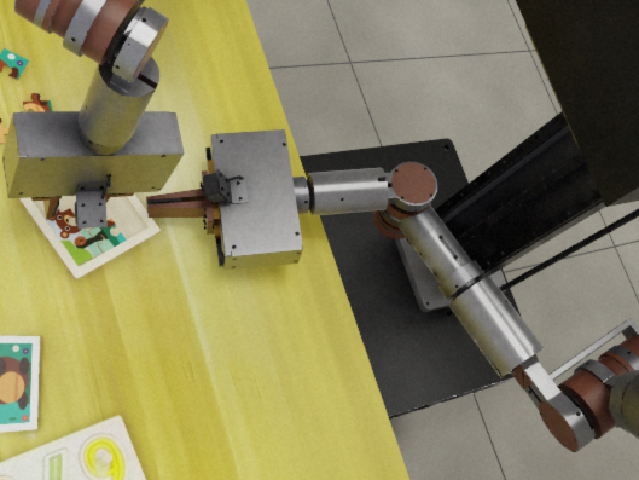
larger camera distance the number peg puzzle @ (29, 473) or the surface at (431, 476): surface at (431, 476)
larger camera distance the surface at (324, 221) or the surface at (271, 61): surface at (271, 61)
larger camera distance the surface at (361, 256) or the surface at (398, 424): surface at (398, 424)
